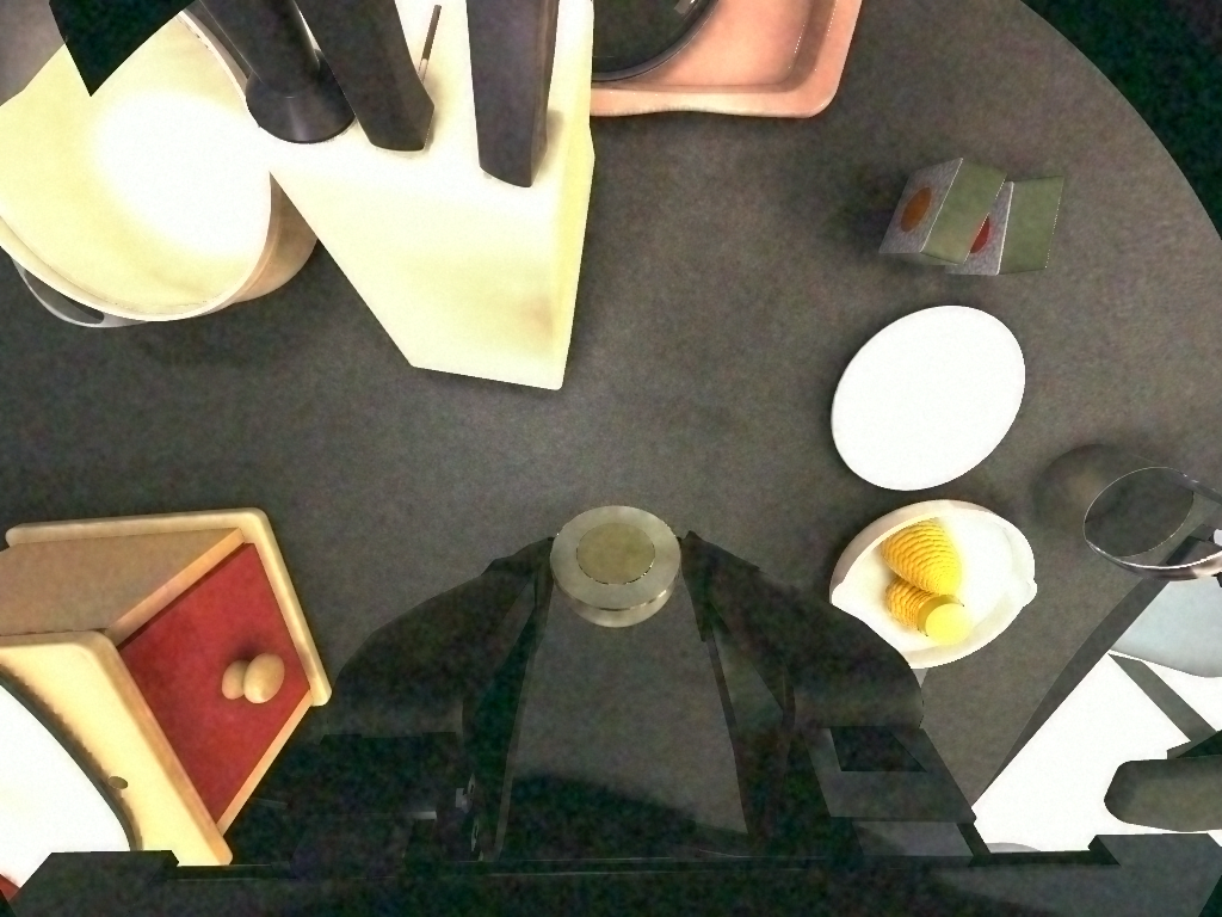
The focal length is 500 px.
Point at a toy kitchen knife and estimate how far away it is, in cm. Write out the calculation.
Pixel: (402, 119)
Edge pixels: (339, 85), (407, 49)
Apparent size = sqrt((407 - 339)**2 + (85 - 49)**2) = 77 px
Actual size ~ 1.6 cm
Distance from the camera = focal length * actual size / apparent size = 500 * 1.6 / 77 = 10.4 cm
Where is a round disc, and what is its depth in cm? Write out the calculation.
Pixel: (645, 559)
Edge pixels: (550, 566), (681, 566)
Apparent size = 681 - 550 = 131 px
Actual size ~ 3.7 cm
Distance from the camera = focal length * actual size / apparent size = 500 * 3.7 / 131 = 14.1 cm
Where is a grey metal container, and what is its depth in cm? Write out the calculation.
Pixel: (1087, 473)
Edge pixels: (1115, 565), (1152, 460)
Apparent size = sqrt((1152 - 1115)**2 + (565 - 460)**2) = 111 px
Actual size ~ 5.9 cm
Distance from the camera = focal length * actual size / apparent size = 500 * 5.9 / 111 = 26.6 cm
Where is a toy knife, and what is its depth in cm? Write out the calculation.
Pixel: (516, 104)
Edge pixels: (472, 94), (548, 94)
Apparent size = 548 - 472 = 76 px
Actual size ~ 1.5 cm
Distance from the camera = focal length * actual size / apparent size = 500 * 1.5 / 76 = 9.9 cm
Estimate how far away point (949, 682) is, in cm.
35.4
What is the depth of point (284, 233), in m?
0.203
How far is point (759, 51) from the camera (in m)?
0.214
